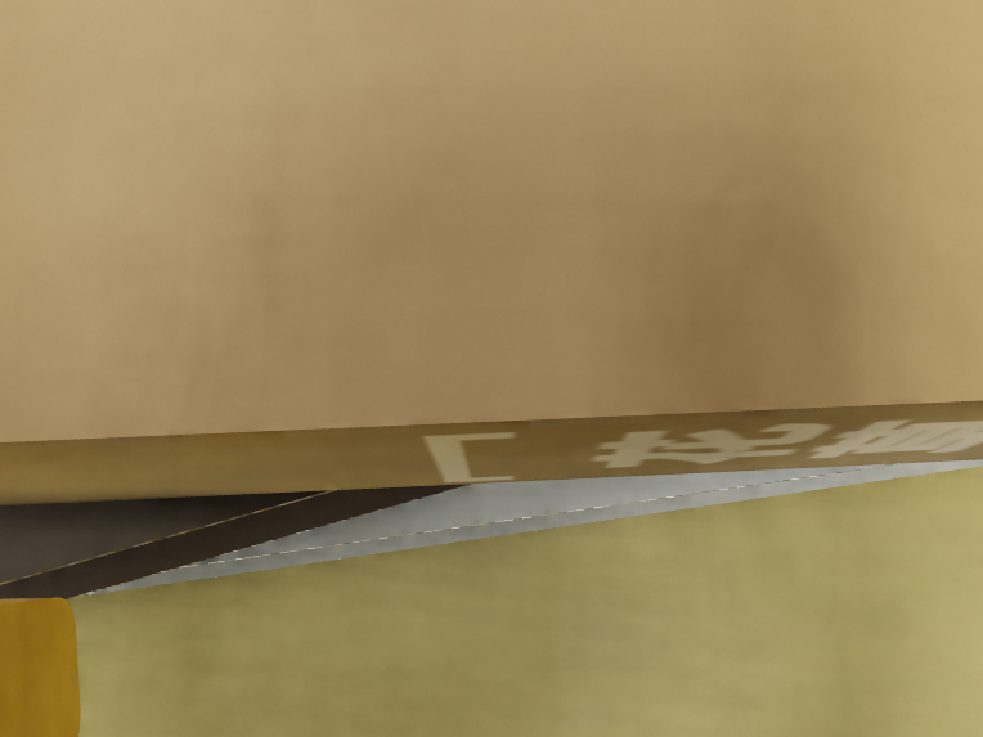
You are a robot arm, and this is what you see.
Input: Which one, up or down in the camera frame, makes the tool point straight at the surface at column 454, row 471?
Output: up
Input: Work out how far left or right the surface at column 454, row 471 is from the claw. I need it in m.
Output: 0.015 left
